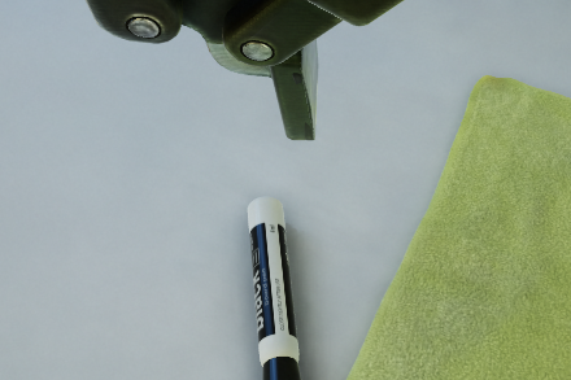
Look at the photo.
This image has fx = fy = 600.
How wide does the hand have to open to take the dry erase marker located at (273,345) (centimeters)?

About 1.7 centimetres.

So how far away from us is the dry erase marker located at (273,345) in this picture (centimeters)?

About 25.3 centimetres.

